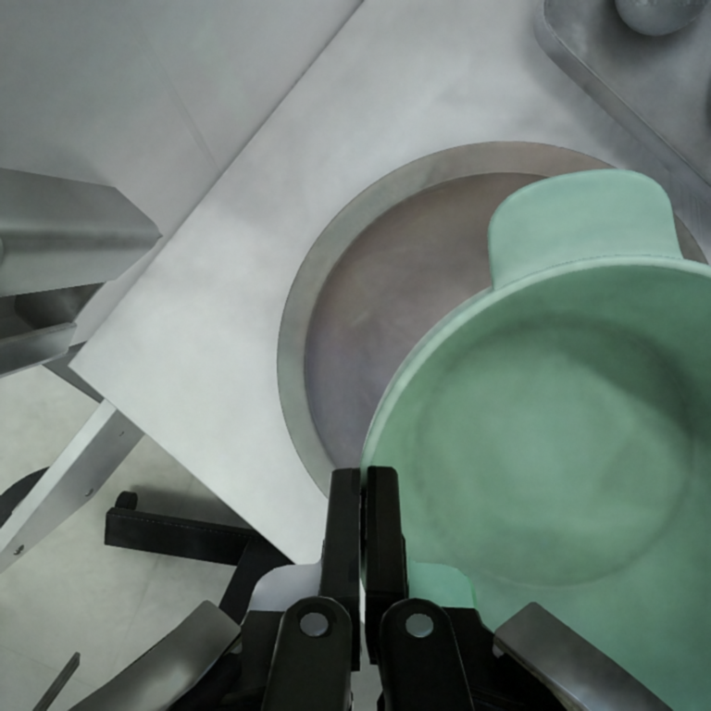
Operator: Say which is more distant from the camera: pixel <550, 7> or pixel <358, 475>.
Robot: Pixel <550, 7> is the farther one.
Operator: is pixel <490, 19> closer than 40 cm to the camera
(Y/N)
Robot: Y
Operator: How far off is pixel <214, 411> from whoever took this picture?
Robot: About 24.9 cm.
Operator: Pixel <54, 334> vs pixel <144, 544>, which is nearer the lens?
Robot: That would be pixel <54, 334>.
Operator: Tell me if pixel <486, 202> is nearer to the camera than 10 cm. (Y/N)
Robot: N
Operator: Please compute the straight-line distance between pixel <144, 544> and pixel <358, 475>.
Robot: About 113.5 cm, straight-line.
